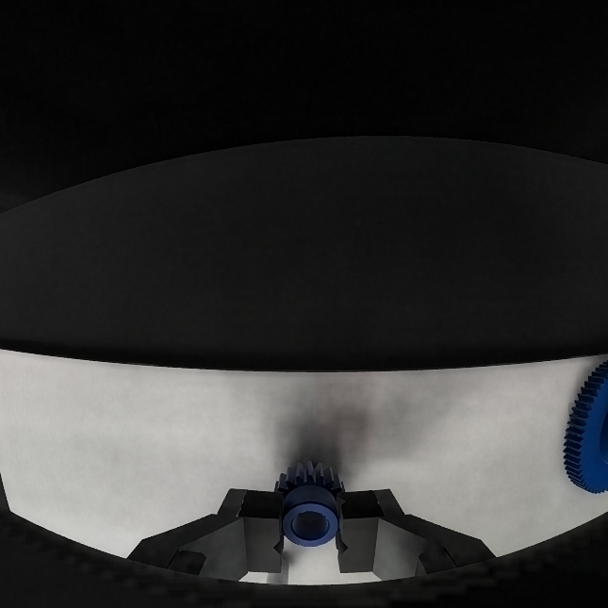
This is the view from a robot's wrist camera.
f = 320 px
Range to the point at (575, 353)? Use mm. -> 106 millimetres
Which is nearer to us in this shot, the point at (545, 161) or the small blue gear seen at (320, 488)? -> the small blue gear seen at (320, 488)
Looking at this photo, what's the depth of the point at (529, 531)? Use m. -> 0.093 metres
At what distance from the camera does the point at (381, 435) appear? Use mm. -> 98 millimetres
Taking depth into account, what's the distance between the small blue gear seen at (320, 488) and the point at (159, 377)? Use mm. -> 63 millimetres
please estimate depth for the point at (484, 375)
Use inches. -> 3.9 inches
